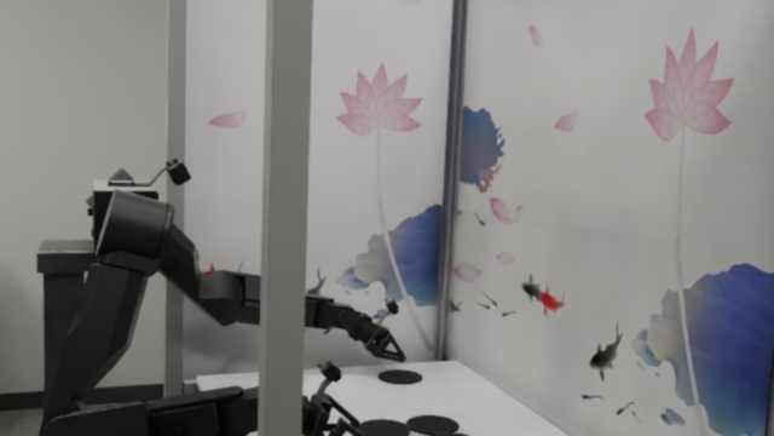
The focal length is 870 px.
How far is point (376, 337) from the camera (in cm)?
225.9
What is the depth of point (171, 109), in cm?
210.4
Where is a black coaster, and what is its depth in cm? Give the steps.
Pixel: (394, 378)
Opposite edges: (377, 376), (422, 376)
Span in the image = 422 - 377 = 45 px
True span ~ 11.3 cm
Distance from the camera = focal length * true span / span in the image = 870 * 11.3 / 45 = 218.5 cm
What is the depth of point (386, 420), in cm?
185.8
